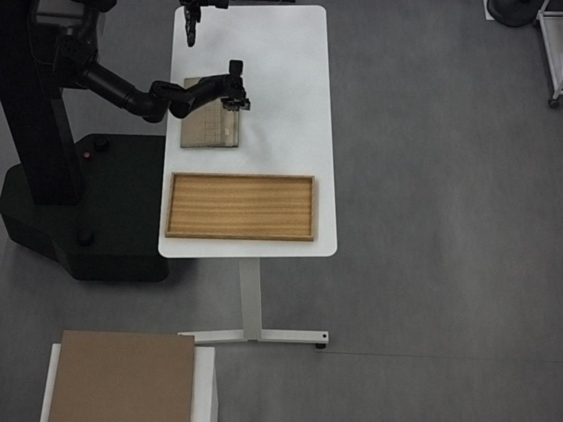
Prompt: Are the camera and the spot at (366,322) separated by more than 9m? True or false?
Response: false

Prompt: is the wooden tray located at (307,237) further away than 5m from cam
True or false?
Response: false

Prompt: Farther one, the spot at (434,231) or the spot at (172,410)?
Response: spot at (434,231)

Prompt: In the actual world, the spot at (561,416) is how far from the wooden tray located at (307,237), in meters? Round it.
Response: 1.3

Prompt: Say the depth of the spot at (561,416). Report lengths in meters. Round it.
Response: 4.0

Prompt: Not the pixel distance, the real one: how far is the spot at (349,101) from the spot at (172,410), in meters? Round it.
Response: 2.0

Prompt: How much farther from the camera is the spot at (349,101) than the spot at (7,357), in meters? Round it.
Response: 0.8

